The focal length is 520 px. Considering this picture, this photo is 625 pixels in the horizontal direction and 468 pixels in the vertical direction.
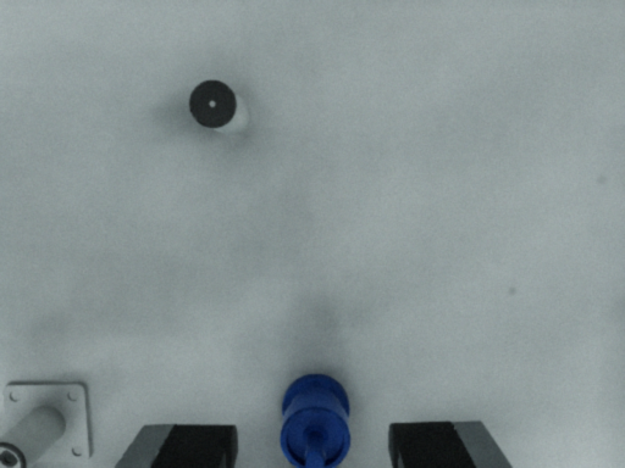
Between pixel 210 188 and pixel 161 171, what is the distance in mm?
10

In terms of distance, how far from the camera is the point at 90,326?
10.9 cm

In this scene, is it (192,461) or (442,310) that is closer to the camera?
(192,461)

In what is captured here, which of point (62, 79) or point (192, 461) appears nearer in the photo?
point (192, 461)

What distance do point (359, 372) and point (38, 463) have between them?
0.240 feet

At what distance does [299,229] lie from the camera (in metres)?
0.106

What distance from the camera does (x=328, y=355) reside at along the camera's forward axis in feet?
0.358

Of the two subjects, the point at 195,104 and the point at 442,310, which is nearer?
the point at 195,104

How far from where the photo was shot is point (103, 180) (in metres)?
0.105

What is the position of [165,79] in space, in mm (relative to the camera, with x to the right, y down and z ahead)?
(-29, -31, 102)

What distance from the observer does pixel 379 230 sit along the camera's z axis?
10.6 centimetres

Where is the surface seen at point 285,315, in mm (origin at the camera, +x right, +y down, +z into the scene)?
(-6, 17, 108)

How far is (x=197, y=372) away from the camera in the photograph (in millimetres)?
110

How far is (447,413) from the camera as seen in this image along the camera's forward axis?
0.362 ft

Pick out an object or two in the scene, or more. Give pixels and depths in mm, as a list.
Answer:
- small blue cylinder (319, 397): 99 mm

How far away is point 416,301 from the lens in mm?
107

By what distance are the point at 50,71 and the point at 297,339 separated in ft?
0.241

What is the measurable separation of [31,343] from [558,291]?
0.111 metres
